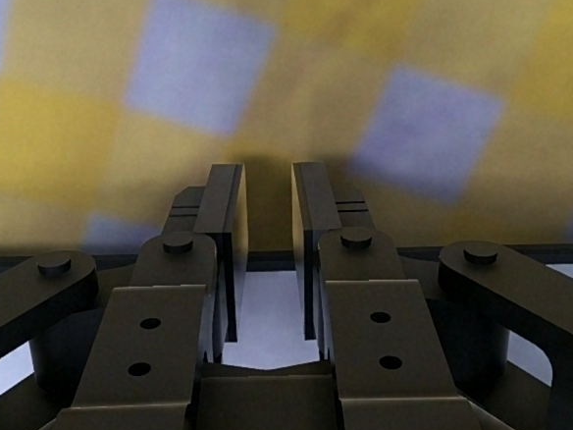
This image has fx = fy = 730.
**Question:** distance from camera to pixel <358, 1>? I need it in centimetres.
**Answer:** Maybe 15.4 cm.

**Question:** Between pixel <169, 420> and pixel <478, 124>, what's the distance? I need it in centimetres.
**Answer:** approx 11.9 cm

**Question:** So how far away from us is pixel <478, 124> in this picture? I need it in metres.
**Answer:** 0.166 m.

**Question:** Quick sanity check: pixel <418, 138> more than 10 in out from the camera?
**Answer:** Nope

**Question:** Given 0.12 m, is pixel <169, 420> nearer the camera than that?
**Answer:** Yep

